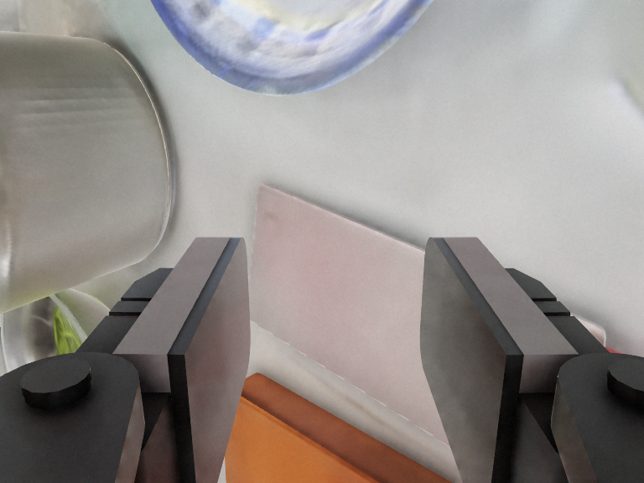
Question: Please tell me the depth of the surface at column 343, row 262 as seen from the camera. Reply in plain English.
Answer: The distance between the camera and the surface at column 343, row 262 comes out to 9.9 inches.

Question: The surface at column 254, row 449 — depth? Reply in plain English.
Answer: Seen from the camera, the surface at column 254, row 449 lies at a depth of 11.7 inches.

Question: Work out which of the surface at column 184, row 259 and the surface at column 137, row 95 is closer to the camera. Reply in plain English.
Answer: Comparing how far the surface at column 184, row 259 and the surface at column 137, row 95 are from the camera, the nearer is the surface at column 184, row 259.

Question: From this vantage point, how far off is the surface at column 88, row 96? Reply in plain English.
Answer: Seen from the camera, the surface at column 88, row 96 lies at a depth of 11.5 inches.

